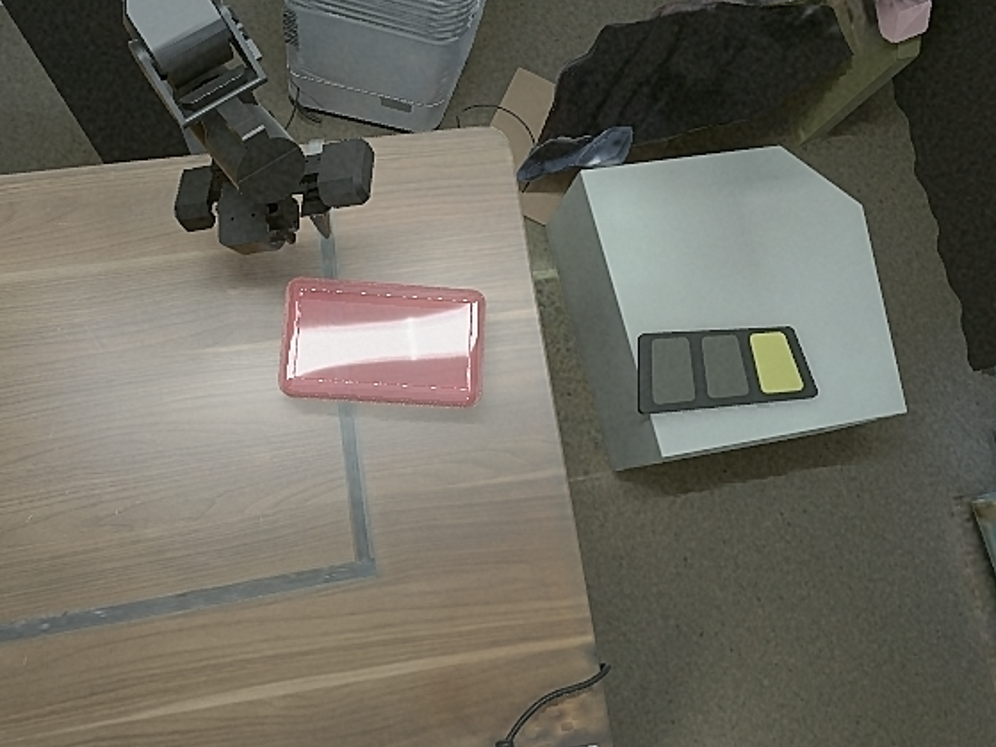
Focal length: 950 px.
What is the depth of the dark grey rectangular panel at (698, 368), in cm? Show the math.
True size ≈ 29.6 cm
Edges: (638, 374), (804, 359)
Apparent size = √((804 - 638)² + (374 - 359)²) = 167 px
Depth = focal length · true size / apparent size = 950 · 29.6 / 167 = 168.4 cm
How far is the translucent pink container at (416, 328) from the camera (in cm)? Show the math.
True size ≈ 20.3 cm
Edges: (281, 336), (484, 351)
Apparent size = √((484 - 281)² + (351 - 336)²) = 204 px
Depth = focal length · true size / apparent size = 950 · 20.3 / 204 = 94.5 cm
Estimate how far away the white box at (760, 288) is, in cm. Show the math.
True size ≈ 55.3 cm
Edges: (573, 329), (874, 264)
Apparent size = √((874 - 573)² + (329 - 264)²) = 308 px
Depth = focal length · true size / apparent size = 950 · 55.3 / 308 = 170.6 cm
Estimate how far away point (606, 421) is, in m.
1.85
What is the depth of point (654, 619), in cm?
183.5
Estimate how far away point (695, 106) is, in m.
1.80
